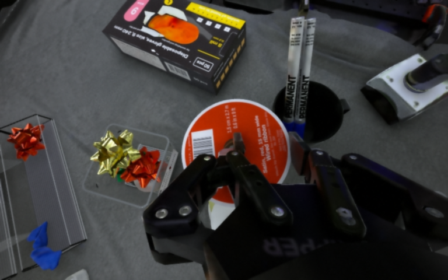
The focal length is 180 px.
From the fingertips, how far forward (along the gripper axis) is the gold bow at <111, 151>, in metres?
0.05 m
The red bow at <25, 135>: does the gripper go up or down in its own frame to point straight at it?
Down
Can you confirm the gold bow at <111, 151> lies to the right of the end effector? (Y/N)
N
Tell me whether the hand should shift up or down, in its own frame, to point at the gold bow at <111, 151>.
Down
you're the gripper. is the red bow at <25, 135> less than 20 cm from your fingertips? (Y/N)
N
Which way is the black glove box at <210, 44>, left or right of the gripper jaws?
Left
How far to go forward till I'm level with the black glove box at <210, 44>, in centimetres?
20 cm
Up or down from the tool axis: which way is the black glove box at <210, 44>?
Up
